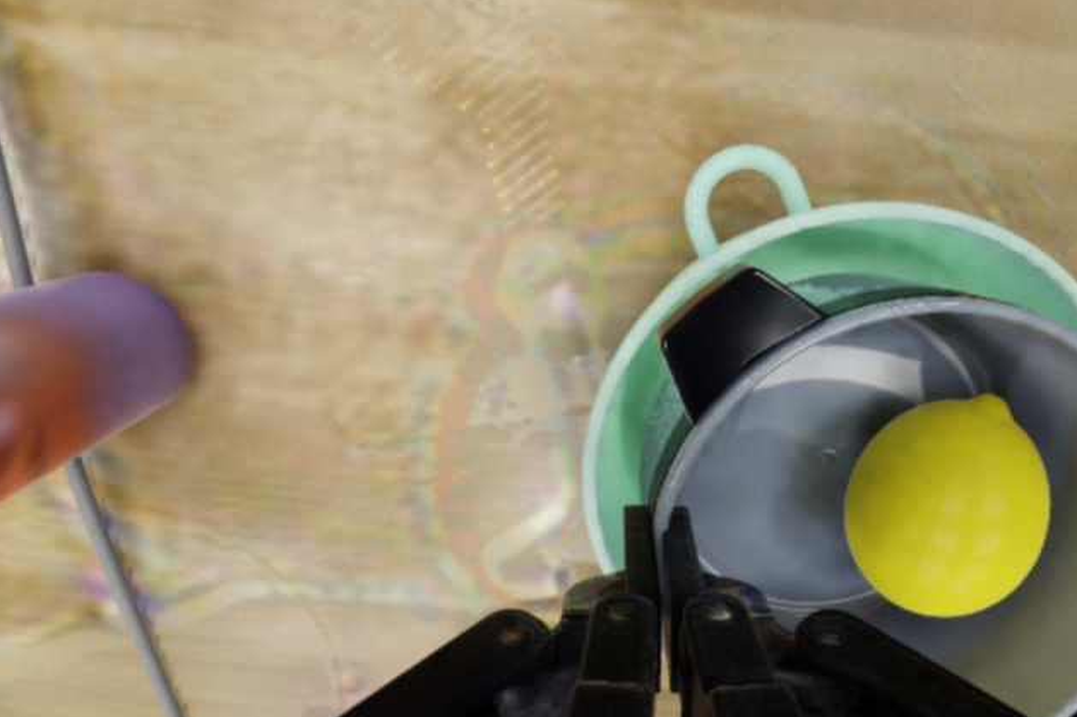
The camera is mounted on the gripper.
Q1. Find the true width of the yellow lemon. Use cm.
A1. Around 5cm.

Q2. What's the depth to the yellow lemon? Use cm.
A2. Around 17cm.

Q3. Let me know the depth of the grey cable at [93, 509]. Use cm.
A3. Around 25cm.

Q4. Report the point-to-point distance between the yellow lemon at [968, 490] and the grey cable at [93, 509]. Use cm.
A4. Around 29cm.

